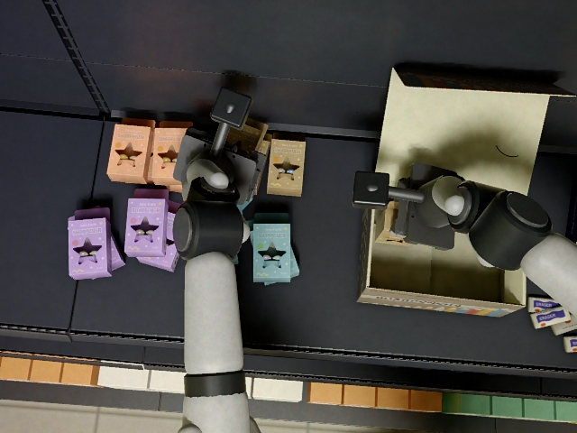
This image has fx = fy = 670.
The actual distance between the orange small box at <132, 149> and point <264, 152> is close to 19 cm.
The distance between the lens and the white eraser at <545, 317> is 95 cm.
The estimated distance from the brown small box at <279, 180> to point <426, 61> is 27 cm.
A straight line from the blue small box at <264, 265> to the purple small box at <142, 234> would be 17 cm long.
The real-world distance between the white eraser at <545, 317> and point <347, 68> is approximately 45 cm.
